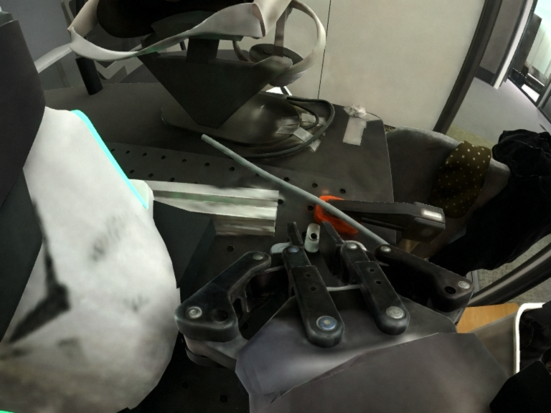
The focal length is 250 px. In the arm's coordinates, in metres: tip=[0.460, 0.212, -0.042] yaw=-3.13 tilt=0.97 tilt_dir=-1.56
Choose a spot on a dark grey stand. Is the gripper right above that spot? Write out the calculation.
Dark grey stand: at (192, 86)
Where the gripper would land: (306, 239)
Offset right in the picture ≈ -0.102 m
Offset up in the picture ≈ 0.151 m
Picture right, in the arm's axes = (cos(yaw), sin(yaw)) = (cos(-3.13), sin(-3.13)) = (-1.000, -0.012)
Picture up, in the arm's axes = (-sin(yaw), cos(yaw)) = (0.012, -1.000)
Move = offset right · picture right + offset up · picture up = -0.102 · (-1.000, -0.012) + 0.151 · (0.012, -1.000) = (0.104, -0.150) m
New position = tip + move = (0.460, 0.212) + (0.104, -0.150) = (0.564, 0.062) m
Distance to move = √(0.104² + (-0.150)²) = 0.183 m
Lined up (within 0.02 m)? 0.183 ≥ 0.02, so no
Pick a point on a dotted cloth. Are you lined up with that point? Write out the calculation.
Dotted cloth: at (453, 190)
Where the gripper would land: (306, 239)
Offset right in the picture ≈ 0.287 m
Offset up in the picture ≈ 0.127 m
Picture right, in the arm's axes = (cos(yaw), sin(yaw)) = (cos(-3.13), sin(-3.13)) = (-1.000, -0.012)
Picture up, in the arm's axes = (-sin(yaw), cos(yaw)) = (0.012, -1.000)
Move = offset right · picture right + offset up · picture up = 0.287 · (-1.000, -0.012) + 0.127 · (0.012, -1.000) = (-0.285, -0.130) m
New position = tip + move = (0.460, 0.212) + (-0.285, -0.130) = (0.175, 0.082) m
Distance to move = √((-0.285)² + (-0.130)²) = 0.313 m
Lined up (within 0.02 m)? 0.313 ≥ 0.02, so no
